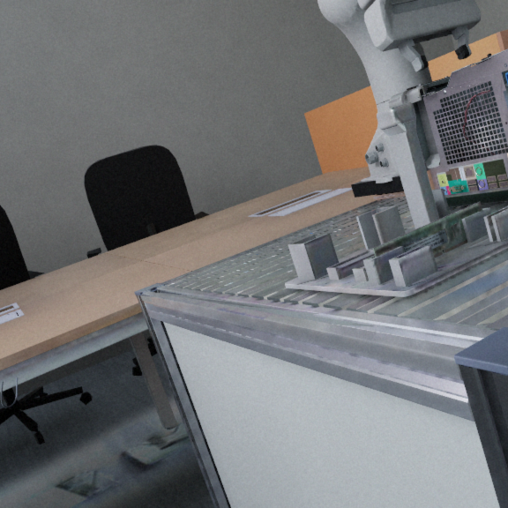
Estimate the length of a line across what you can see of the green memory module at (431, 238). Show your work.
True span ≈ 3.1 cm
Edge pixels: (426, 225), (439, 255)
Apparent span = √((439 − 426)² + (255 − 225)²) = 33 px
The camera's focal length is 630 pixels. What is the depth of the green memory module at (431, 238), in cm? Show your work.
Distance from the camera = focal length × true span / apparent span = 630 × 3.1 / 33 = 59.2 cm
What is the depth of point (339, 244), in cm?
86.2
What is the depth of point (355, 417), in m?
0.526
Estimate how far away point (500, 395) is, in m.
0.328
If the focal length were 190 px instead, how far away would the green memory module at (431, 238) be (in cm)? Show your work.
Distance from the camera = focal length × true span / apparent span = 190 × 3.1 / 33 = 17.8 cm
